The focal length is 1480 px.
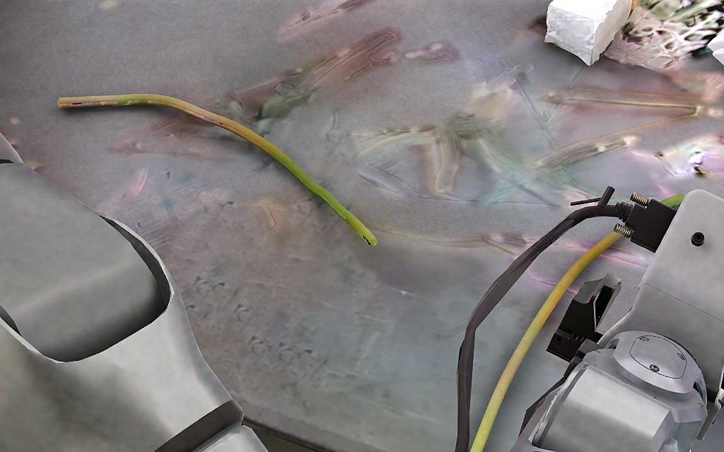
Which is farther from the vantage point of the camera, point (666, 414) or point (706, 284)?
point (706, 284)

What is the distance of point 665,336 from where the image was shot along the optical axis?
2.261 ft

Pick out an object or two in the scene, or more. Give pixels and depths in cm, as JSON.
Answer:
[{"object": "yellow-green stem", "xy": [360, 229], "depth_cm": 91.8}]

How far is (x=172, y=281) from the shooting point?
0.520m

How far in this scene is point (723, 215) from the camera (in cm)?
68.8

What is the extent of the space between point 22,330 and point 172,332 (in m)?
0.053

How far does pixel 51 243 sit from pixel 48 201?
22 millimetres

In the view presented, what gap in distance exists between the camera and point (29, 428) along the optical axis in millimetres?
486

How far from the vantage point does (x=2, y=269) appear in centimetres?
49.2

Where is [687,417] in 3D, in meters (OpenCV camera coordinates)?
(0.133, 0.079, 0.604)

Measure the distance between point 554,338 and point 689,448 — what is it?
12.9 cm

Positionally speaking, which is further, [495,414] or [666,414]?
[495,414]

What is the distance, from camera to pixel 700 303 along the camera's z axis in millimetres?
677

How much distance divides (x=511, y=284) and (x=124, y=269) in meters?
0.204

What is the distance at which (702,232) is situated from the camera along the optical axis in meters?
0.686

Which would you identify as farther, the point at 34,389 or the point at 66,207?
the point at 66,207

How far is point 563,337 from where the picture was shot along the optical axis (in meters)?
0.734

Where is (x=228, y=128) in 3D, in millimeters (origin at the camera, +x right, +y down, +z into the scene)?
(-88, -64, 975)
